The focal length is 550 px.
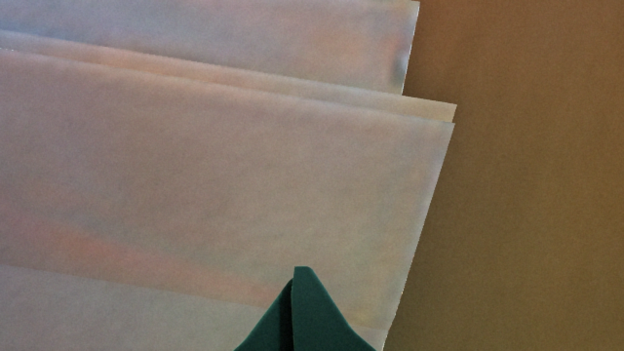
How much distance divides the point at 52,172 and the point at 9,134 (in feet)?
0.048

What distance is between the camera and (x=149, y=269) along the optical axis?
141 mm

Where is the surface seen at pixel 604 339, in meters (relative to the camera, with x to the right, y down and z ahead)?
(0.108, 0.061, 0.203)

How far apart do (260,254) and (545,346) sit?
5.03 inches

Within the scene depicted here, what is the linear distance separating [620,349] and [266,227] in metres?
0.152

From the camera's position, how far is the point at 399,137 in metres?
0.130

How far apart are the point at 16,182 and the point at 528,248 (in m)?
0.169

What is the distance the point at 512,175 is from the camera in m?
0.201

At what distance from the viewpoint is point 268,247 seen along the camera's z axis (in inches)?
5.32

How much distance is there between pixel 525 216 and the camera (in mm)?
202

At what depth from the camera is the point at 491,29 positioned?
0.199 meters

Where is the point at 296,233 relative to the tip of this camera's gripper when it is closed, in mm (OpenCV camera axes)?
(-2, -10, 26)

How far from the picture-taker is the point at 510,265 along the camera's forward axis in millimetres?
202

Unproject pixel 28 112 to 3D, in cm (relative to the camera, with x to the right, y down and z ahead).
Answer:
(-7.2, -1.6, 14.0)

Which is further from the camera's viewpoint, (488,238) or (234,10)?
(488,238)

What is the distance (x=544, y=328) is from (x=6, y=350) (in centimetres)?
17.7

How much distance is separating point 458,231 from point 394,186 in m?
0.082

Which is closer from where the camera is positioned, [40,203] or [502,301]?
[40,203]

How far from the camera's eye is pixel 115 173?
140 millimetres

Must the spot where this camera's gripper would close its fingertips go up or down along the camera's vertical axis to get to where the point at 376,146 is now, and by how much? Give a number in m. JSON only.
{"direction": "up", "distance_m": 0.031}

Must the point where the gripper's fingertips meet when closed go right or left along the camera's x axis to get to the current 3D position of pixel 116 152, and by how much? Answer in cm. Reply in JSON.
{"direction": "left", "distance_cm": 4.7}

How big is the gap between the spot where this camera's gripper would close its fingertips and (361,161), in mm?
39

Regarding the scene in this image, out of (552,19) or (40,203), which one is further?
(552,19)

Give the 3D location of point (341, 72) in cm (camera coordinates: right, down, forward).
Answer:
(0.7, -2.6, 13.8)

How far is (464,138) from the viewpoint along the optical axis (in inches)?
7.90
